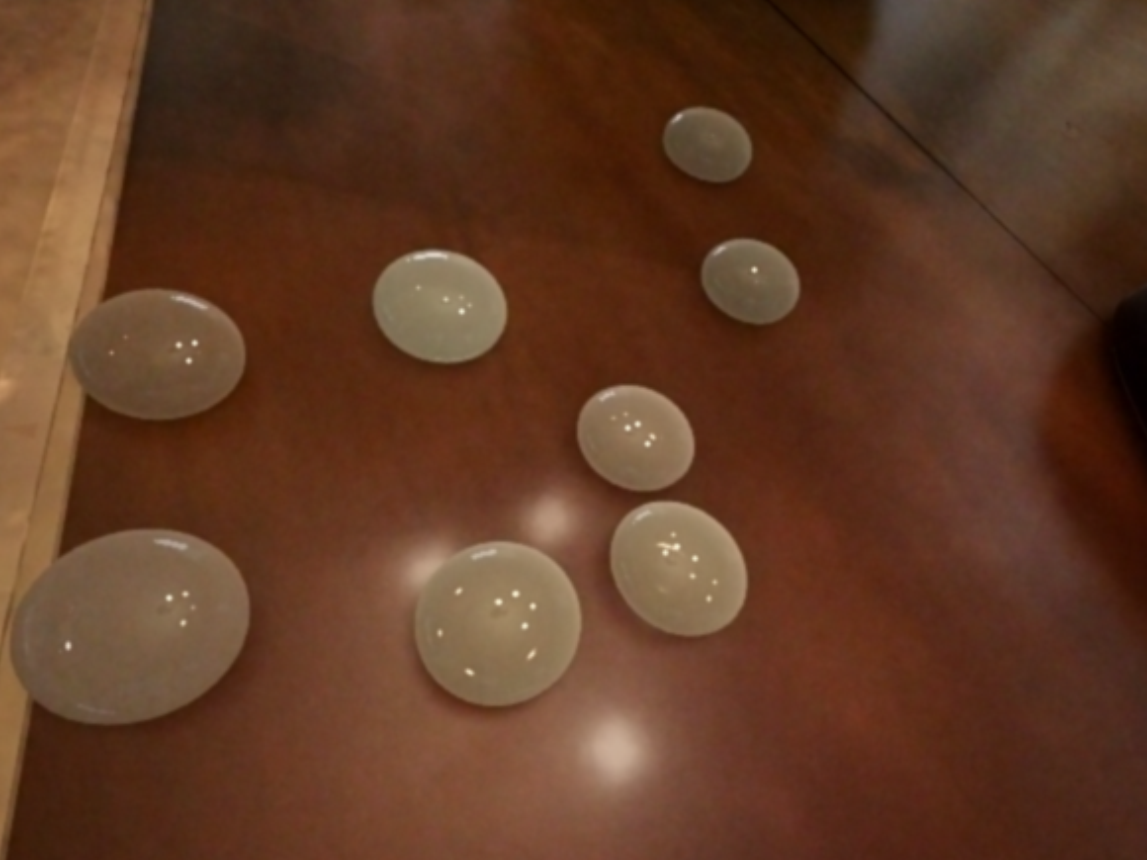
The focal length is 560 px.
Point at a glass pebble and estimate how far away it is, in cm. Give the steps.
Pixel: (97, 625)
Edges: (129, 529), (129, 723)
Span in pixels = 723 - 529 = 194 px
Physical span ≈ 1.9 cm
Distance = focal length × physical span / span in pixels = 560 × 1.9 / 194 = 5.5 cm
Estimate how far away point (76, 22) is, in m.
0.109
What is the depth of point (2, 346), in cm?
7.3
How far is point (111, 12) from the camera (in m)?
0.112
